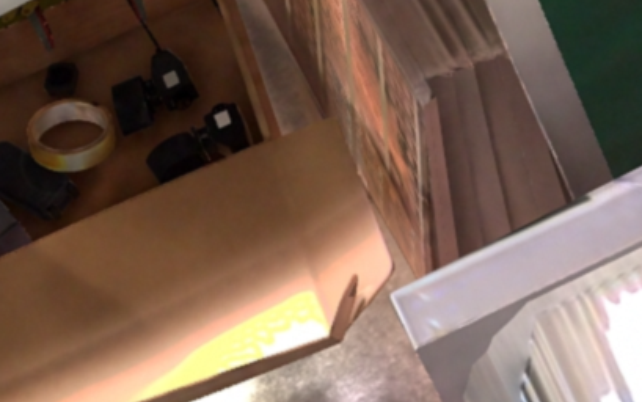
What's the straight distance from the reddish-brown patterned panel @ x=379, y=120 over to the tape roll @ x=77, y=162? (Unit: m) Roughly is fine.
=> ~0.4 metres
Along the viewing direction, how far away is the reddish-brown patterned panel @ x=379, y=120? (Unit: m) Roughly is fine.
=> ~3.5 metres
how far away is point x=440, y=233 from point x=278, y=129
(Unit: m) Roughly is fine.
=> ~0.3 metres
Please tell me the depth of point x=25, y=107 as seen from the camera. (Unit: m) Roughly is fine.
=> ~3.8 metres
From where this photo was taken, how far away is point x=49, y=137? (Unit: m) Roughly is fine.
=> ~3.8 metres
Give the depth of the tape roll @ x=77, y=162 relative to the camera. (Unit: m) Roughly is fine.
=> ~3.7 metres
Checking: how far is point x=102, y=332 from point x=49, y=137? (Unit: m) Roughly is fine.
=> ~0.3 metres
